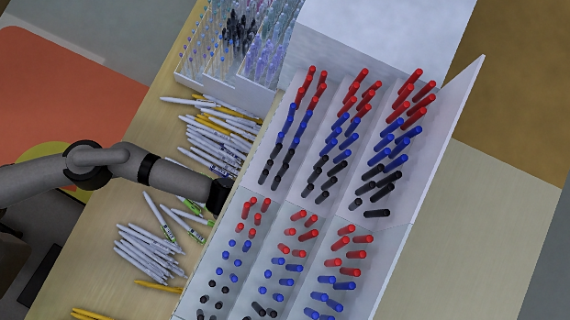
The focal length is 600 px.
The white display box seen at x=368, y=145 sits 82 centimetres from the camera.
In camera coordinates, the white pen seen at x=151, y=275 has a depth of 133 centimetres.
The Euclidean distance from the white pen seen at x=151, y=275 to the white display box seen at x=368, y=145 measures 71 centimetres.
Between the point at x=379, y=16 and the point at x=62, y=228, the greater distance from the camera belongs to the point at x=62, y=228.
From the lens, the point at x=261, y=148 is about 94 centimetres away.
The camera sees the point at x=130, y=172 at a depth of 117 centimetres.
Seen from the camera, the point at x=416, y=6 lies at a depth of 84 centimetres.
